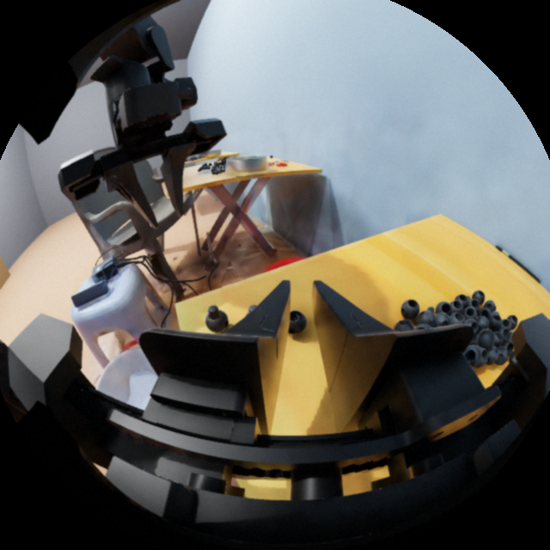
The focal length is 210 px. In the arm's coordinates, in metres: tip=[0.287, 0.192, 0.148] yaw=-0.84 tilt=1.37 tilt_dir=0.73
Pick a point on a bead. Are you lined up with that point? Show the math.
Bead: pixel (412, 311)
Spot straight below the gripper: (296, 343)
Error right in the picture ≈ 0.098 m
Error up in the picture ≈ 0.015 m
Picture right, in the arm's axes = (cos(yaw), sin(yaw)) = (cos(-0.84), sin(-0.84)) = (0.667, -0.745)
Picture up, in the arm's axes = (-sin(yaw), cos(yaw)) = (0.745, 0.667)
Move = error right × picture right + error up × picture up = 0.098 × (0.667, -0.745) + 0.015 × (0.745, 0.667) = (0.077, -0.063) m
Target = tip + move = (0.287, 0.192) + (0.077, -0.063) = (0.364, 0.129) m
Length of the move = √(0.077² + (-0.063)²) = 0.099 m
Lined up (within 0.02 m)? 0.099 ≥ 0.02, so no
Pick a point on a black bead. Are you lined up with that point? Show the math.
Black bead: pixel (210, 325)
Spot straight below the gripper: (296, 343)
Error right in the picture ≈ -0.061 m
Error up in the picture ≈ 0.002 m
Picture right, in the arm's axes = (cos(yaw), sin(yaw)) = (cos(-0.84), sin(-0.84)) = (0.667, -0.745)
Picture up, in the arm's axes = (-sin(yaw), cos(yaw)) = (0.745, 0.667)
Move = error right × picture right + error up × picture up = -0.061 × (0.667, -0.745) + 0.002 × (0.745, 0.667) = (-0.039, 0.047) m
Target = tip + move = (0.287, 0.192) + (-0.039, 0.047) = (0.248, 0.239) m
Length of the move = √((-0.039)² + 0.047²) = 0.061 m
Lined up (within 0.02 m)? 0.061 ≥ 0.02, so no
